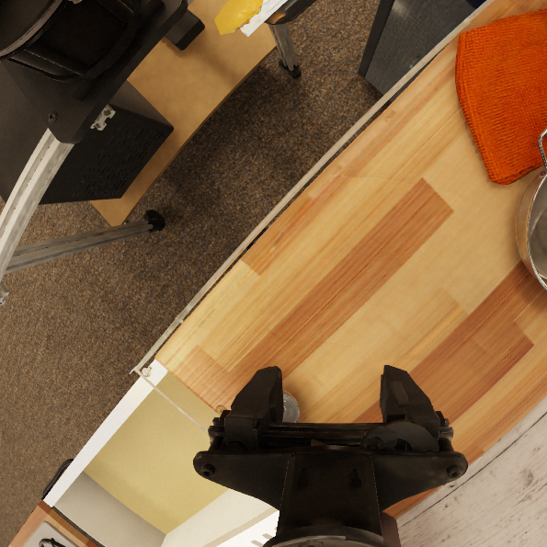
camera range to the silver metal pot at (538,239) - 0.206 m
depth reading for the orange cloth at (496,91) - 0.180 m
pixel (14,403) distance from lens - 1.036 m
